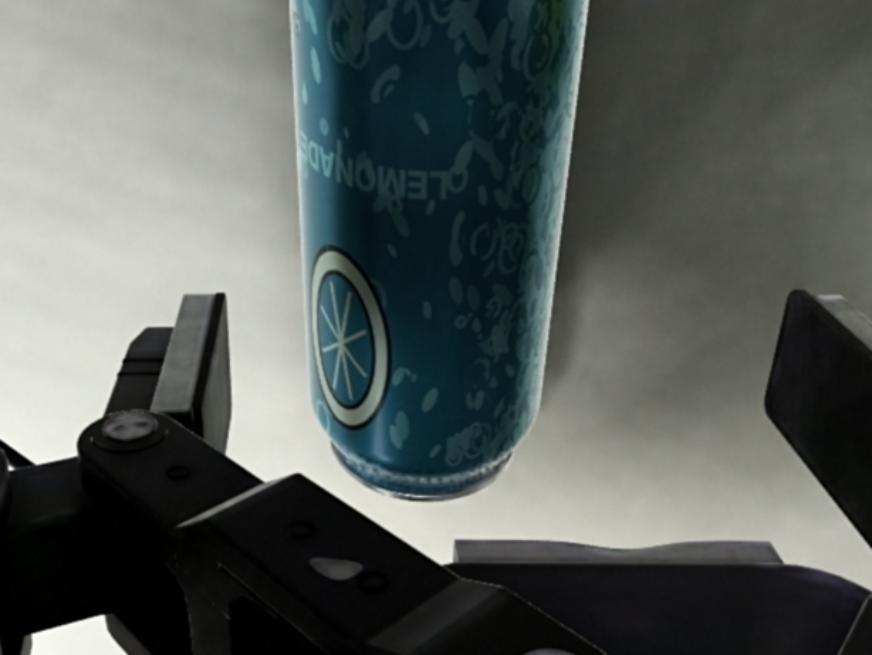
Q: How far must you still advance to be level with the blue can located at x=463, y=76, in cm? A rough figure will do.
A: That'd be 4 cm.
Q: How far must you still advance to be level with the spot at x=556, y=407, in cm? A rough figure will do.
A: That'd be 13 cm.
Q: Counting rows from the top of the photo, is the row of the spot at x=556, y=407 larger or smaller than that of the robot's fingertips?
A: The row number is larger for the spot at x=556, y=407.
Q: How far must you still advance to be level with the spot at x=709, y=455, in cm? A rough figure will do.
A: That'd be 14 cm.
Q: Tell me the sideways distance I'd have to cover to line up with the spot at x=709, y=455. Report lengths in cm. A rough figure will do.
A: 11 cm to the right.
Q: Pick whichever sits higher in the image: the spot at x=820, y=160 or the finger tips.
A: The spot at x=820, y=160 is higher in the image.
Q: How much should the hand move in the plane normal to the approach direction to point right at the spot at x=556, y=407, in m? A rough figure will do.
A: It's 0.05 m to the right and 0.10 m down in the gripper's frame.
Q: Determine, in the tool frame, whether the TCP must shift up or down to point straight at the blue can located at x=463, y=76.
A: It's up.
